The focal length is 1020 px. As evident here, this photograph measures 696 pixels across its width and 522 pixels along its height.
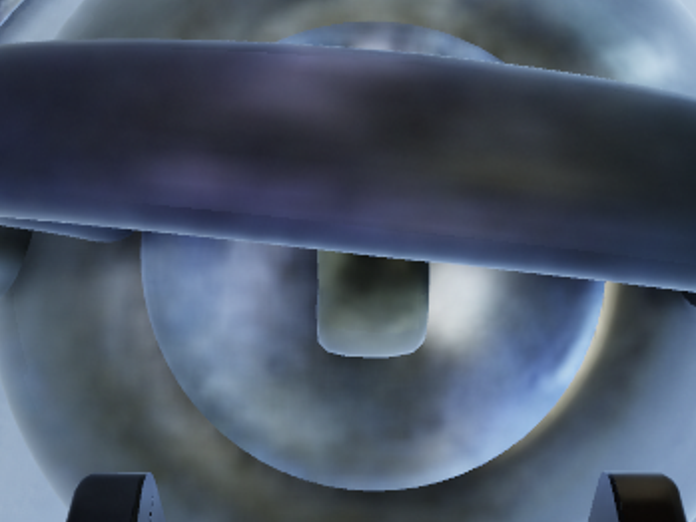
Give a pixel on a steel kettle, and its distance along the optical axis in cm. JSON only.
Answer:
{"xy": [210, 112], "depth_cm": 7.6}

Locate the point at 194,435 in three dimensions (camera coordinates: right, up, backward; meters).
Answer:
(-0.027, -0.030, -0.180)

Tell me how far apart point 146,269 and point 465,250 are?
11.0 centimetres

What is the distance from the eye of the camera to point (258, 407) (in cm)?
17.3

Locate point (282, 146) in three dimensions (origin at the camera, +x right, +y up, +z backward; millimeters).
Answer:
(-5, 8, -74)

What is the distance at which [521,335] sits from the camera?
0.169 meters

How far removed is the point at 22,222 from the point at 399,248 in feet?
0.309

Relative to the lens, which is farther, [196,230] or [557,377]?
[557,377]

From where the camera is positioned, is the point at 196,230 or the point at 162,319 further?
the point at 162,319

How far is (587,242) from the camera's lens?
75 mm

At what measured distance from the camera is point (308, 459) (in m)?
0.174

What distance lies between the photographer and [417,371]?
6.64 inches

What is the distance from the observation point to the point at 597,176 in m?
0.073

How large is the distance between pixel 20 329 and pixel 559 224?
0.146 m

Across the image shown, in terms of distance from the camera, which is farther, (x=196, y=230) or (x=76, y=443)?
(x=76, y=443)

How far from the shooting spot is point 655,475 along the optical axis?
0.097 m

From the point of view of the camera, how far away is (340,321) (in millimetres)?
142

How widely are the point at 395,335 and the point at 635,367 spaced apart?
5.6 cm
